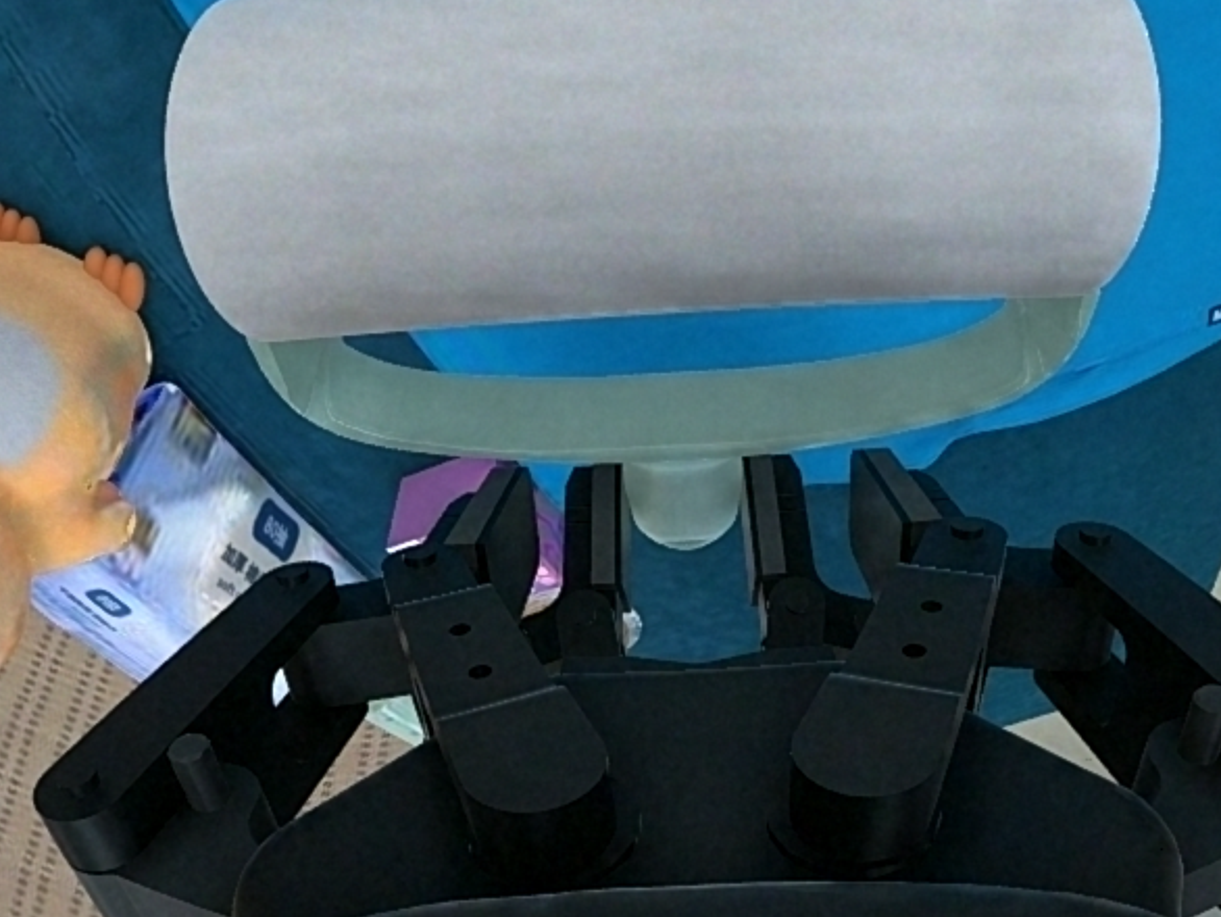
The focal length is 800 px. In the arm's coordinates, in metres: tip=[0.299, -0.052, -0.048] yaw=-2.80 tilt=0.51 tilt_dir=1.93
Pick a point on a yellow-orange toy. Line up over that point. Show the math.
Yellow-orange toy: at (67, 347)
Spot straight below the gripper: (690, 477)
Gap right in the image: about -0.250 m
Gap up in the image: about -0.035 m, ignoring height (the point only appears above the landing spot because of the viewpoint)
Image right, in the arm's axes = (cos(yaw), sin(yaw)) = (cos(-2.80), sin(-2.80)) = (-0.942, -0.335)
Image up, in the arm's axes = (-sin(yaw), cos(yaw)) = (0.335, -0.942)
Move = gap right * image right + gap up * image up = -0.250 * (-0.942, -0.335) + (-0.035) * (0.335, -0.942) = (0.224, 0.117) m
New position = tip + move = (0.299, -0.052) + (0.224, 0.117) = (0.523, 0.065) m
Distance to move = sqrt(0.224^2 + 0.117^2) = 0.253 m
Lined up to begin with (within 0.02 m)? 0.253 >= 0.02, so no
